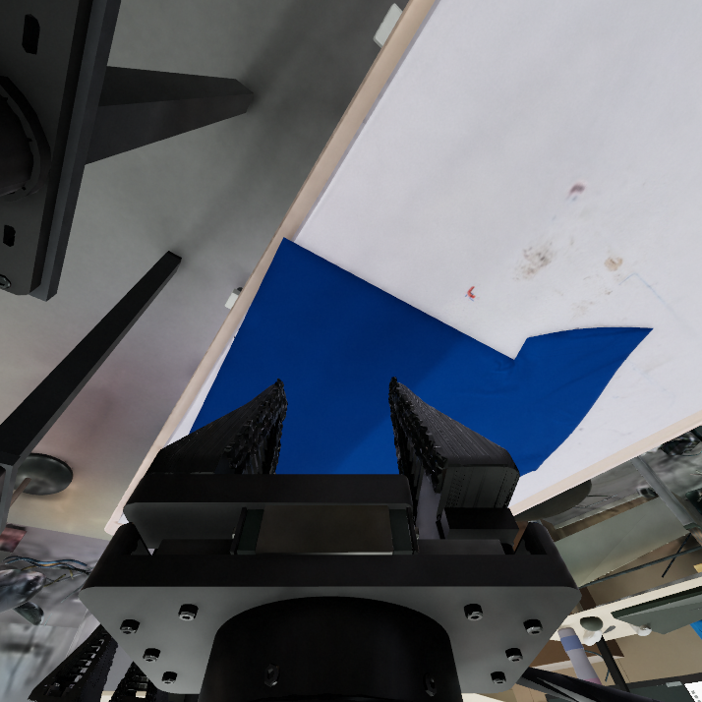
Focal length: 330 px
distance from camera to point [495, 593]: 0.07 metres.
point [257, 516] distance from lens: 0.08 metres.
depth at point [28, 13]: 0.13 metres.
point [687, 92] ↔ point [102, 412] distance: 1.68 metres.
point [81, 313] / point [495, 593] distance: 1.30 metres.
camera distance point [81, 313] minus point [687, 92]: 0.81 metres.
